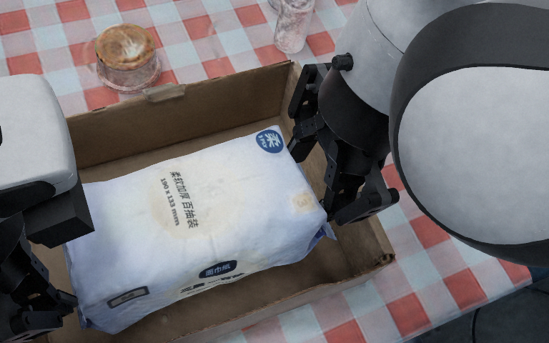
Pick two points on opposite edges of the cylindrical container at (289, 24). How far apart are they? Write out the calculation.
Real span ≈ 4.5 cm
Opposite edges: (276, 22), (308, 28)
Apparent span = √((308 − 276)² + (28 − 22)²) = 33 px
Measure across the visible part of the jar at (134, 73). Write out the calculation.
Real span ≈ 8.1 cm
Opposite edges: (99, 79), (160, 69)
Apparent span = √((160 − 99)² + (79 − 69)²) = 62 px
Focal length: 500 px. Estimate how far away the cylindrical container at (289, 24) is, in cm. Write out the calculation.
Distance = focal length × real span ÷ apparent span = 500 × 4.5 ÷ 33 = 68.2 cm
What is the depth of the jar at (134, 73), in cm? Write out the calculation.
Distance = focal length × real span ÷ apparent span = 500 × 8.1 ÷ 62 = 65.3 cm
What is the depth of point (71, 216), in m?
0.250
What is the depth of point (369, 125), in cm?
33.4
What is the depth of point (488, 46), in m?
0.157
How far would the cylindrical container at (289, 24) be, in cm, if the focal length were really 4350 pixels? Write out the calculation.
Distance = focal length × real span ÷ apparent span = 4350 × 4.5 ÷ 33 = 593.2 cm
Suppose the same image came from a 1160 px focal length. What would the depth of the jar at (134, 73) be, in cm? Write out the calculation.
Distance = focal length × real span ÷ apparent span = 1160 × 8.1 ÷ 62 = 151.5 cm
